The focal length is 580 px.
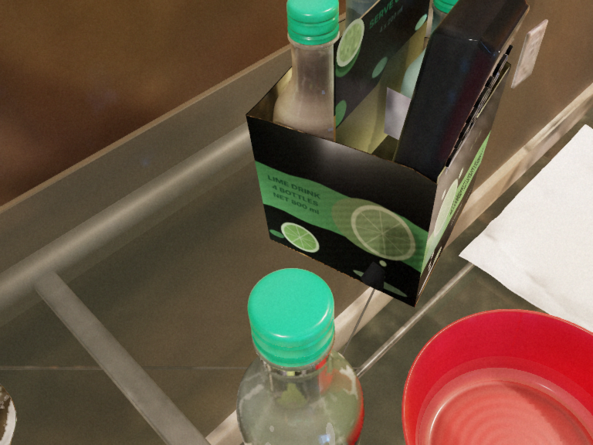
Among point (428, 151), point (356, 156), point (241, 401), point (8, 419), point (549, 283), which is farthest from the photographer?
point (549, 283)

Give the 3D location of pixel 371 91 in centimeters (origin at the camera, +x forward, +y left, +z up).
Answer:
(31.6, -4.1, 7.1)

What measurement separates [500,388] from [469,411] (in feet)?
0.074

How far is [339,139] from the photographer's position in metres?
0.306

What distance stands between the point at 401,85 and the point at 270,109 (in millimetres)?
80

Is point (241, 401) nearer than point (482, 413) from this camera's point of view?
Yes

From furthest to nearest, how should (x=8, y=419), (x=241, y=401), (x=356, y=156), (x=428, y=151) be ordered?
(x=8, y=419) > (x=356, y=156) > (x=428, y=151) > (x=241, y=401)

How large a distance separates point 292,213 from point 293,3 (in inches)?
5.06

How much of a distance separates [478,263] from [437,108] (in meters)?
0.154

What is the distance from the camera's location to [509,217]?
0.393 metres

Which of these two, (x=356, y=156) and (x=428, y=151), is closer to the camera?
(x=428, y=151)

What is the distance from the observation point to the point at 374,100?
324 millimetres

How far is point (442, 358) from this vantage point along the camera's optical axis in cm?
30.1

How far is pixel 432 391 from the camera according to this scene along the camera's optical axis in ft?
1.007

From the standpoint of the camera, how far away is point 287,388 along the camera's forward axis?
18.6 centimetres

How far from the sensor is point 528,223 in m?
0.390

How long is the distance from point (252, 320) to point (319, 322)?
19 millimetres

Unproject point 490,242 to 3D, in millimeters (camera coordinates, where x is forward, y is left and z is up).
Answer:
(382, -128, -13)

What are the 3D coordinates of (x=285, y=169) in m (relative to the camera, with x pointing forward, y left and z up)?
(0.329, 0.006, 0.030)

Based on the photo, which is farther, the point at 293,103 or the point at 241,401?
the point at 293,103

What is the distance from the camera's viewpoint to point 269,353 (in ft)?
0.563

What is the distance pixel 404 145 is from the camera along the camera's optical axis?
28.1 centimetres

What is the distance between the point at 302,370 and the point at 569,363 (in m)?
0.191
